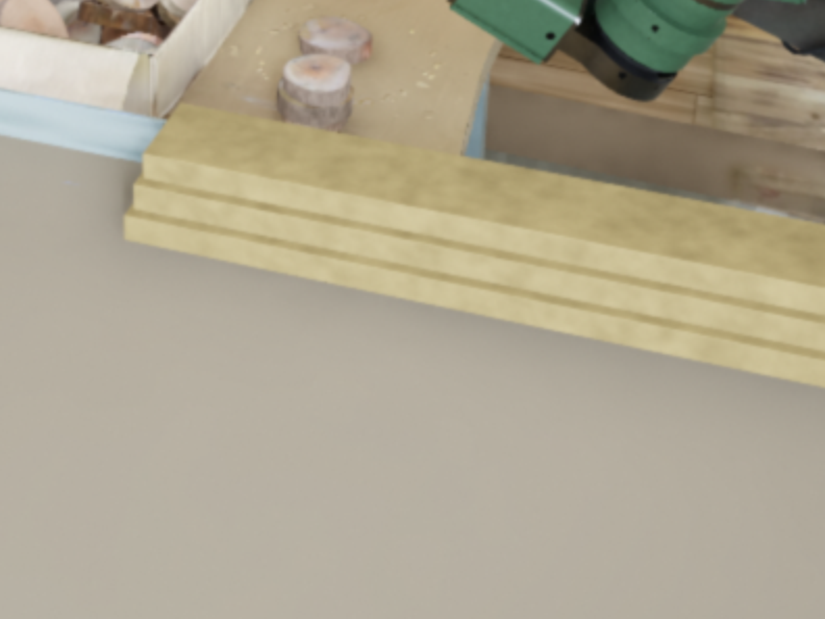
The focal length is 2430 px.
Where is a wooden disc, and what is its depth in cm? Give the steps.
Location: (309, 82)
Opposite edges: (283, 81), (351, 81)
Apparent size = 351 - 283 = 68 px
Physical size: about 6.1 cm
Depth = focal length * physical size / apparent size = 2430 * 6.1 / 68 = 218.0 cm
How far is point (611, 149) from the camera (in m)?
3.521
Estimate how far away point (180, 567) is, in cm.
154.1
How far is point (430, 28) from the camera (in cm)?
240.6
